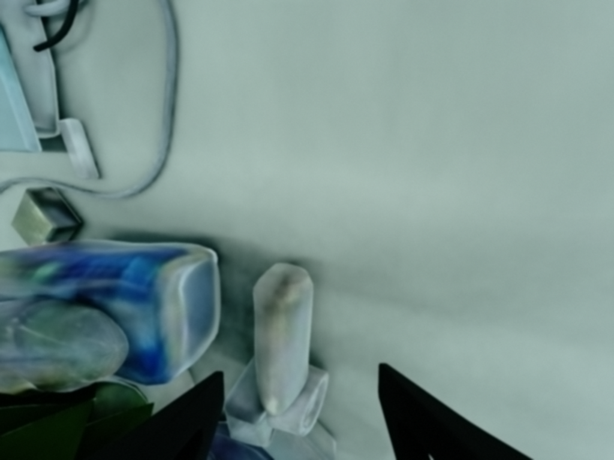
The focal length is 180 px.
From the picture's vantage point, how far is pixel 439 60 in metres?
0.087

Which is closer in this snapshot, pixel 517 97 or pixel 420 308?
pixel 517 97

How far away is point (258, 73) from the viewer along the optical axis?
0.108 metres

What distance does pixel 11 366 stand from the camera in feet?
0.298

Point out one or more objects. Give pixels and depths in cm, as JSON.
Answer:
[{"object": "shiny metallic cube", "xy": [45, 211], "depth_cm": 16.6}, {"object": "pale grey bar", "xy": [84, 154], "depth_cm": 15.1}]

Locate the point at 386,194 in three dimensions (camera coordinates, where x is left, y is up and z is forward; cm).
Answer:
(-4.8, 2.1, 10.8)

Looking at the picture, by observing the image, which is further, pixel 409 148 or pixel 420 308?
pixel 420 308

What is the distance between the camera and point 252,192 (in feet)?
0.424

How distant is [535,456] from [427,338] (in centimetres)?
11.7

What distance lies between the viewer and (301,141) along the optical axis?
11.2 cm

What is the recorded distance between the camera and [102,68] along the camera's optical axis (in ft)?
0.436

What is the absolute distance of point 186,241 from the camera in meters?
0.157

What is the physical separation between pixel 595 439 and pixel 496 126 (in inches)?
8.23

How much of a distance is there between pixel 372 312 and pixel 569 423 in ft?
0.460

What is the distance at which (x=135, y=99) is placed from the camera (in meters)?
0.133

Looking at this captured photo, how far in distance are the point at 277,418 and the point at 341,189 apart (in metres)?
0.150

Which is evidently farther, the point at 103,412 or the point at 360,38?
the point at 103,412

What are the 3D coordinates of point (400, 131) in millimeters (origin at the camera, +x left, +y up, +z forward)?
(-51, 54, 98)
